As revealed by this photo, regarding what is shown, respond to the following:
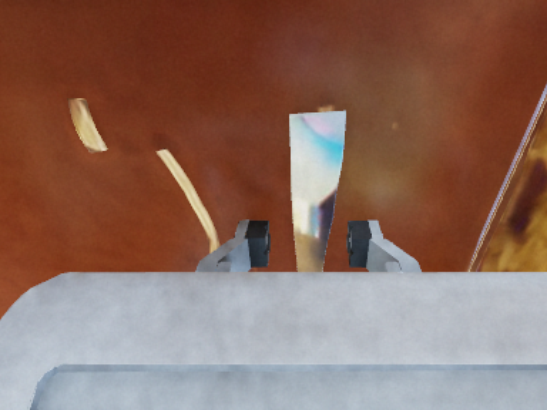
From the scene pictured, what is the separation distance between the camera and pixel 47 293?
127 mm

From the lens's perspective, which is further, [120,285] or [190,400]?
[120,285]

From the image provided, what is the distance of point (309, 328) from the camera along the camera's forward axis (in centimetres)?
10.6

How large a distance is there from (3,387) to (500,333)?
0.456 ft

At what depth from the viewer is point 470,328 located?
10.1 centimetres

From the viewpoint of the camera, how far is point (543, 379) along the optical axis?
88 mm

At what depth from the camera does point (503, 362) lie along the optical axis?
0.298ft

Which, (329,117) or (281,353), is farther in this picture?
(329,117)

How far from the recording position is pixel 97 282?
12.9cm

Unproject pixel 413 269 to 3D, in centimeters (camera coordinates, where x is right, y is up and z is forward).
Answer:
(5.6, -2.6, 13.4)

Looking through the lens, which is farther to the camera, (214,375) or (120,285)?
(120,285)

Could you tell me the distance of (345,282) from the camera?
0.120 metres

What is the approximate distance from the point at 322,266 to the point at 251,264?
1.76 inches

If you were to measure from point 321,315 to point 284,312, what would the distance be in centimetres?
1.2

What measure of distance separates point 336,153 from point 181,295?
0.088 metres

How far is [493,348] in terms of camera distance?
0.095m

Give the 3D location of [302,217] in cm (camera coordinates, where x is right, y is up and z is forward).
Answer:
(1.5, -0.6, 17.4)
